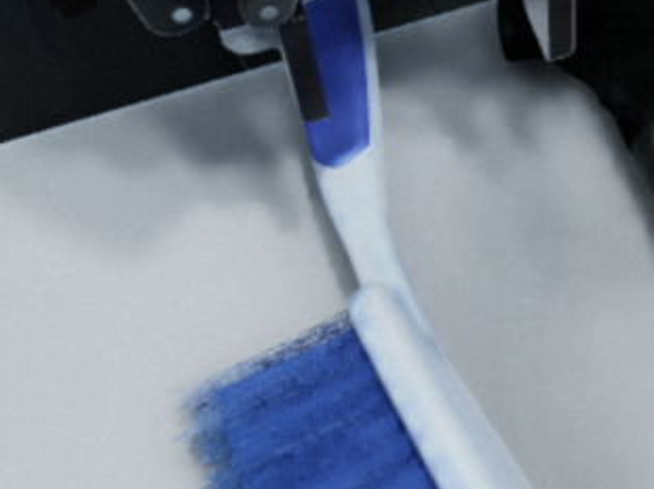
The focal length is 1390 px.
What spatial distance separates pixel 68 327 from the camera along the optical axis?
1.352ft

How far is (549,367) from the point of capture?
395mm

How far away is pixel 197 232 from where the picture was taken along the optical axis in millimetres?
424

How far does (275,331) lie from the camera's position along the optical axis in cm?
40.6

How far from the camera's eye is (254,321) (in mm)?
408

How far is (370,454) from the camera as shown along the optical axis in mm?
342

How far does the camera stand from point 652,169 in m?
0.394

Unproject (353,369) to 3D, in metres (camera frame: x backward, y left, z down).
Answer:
(-0.354, -0.006, 0.031)

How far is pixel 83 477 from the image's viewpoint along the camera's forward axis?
1.280ft

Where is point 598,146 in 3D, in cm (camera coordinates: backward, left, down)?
(-42.7, -8.1, -3.0)

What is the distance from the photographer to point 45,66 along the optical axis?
152.2 centimetres

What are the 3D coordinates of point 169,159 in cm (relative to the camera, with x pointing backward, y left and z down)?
(-43.7, 5.0, -2.7)
